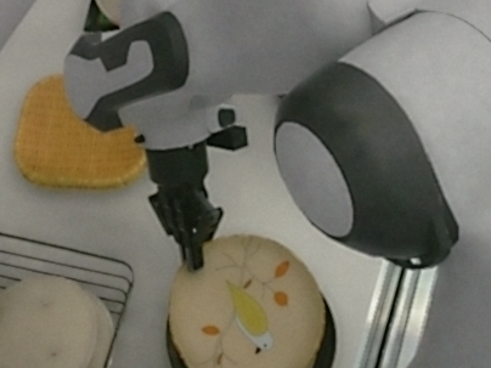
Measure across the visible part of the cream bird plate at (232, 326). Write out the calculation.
Actual span ≈ 20.1 cm
Edge pixels: (168, 314), (324, 314)
Span in pixels = 324 - 168 = 156 px
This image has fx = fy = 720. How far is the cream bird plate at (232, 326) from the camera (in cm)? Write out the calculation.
Depth = focal length · actual span / span in pixels = 720 · 20.1 / 156 = 92.8 cm
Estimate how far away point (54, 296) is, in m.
0.926
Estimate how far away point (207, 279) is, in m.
0.930
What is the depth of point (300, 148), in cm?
36.7
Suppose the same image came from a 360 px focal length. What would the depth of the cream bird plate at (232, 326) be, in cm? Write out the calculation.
Depth = focal length · actual span / span in pixels = 360 · 20.1 / 156 = 46.4 cm
